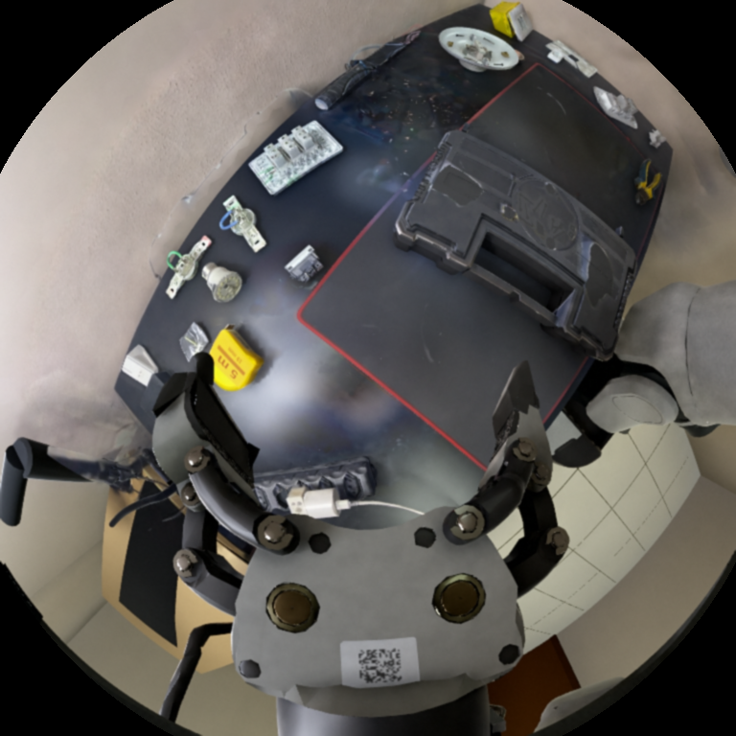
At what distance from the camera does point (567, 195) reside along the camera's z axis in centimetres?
24.9

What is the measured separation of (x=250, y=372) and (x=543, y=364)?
1.246 ft

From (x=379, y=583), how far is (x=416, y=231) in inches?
11.58

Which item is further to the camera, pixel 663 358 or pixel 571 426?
pixel 571 426

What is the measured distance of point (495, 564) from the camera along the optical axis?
0.177ft

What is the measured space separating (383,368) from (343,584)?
0.302m

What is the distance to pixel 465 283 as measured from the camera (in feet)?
1.088

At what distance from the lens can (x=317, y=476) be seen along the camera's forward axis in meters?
0.339

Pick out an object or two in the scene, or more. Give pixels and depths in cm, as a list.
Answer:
- small electrical module [300,273]: 32.3 cm
- white plug adapter [309,503]: 30.5 cm
- white ceiling lamp holder [470,65]: 27.0 cm
- black tool case [540,230]: 25.9 cm
- yellow tape measure [235,365]: 32.6 cm

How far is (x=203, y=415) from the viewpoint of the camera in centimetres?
8.3

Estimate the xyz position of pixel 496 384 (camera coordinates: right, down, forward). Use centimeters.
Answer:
(16.6, 2.2, 34.4)

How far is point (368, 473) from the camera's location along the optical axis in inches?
13.19

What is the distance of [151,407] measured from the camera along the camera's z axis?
1.145 ft

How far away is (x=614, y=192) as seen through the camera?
291 millimetres

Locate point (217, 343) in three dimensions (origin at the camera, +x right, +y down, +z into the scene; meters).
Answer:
(-0.189, -0.031, 0.324)

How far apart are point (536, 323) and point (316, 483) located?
0.352 metres

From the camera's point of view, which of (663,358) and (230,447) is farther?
(663,358)

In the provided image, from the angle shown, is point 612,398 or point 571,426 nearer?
point 612,398
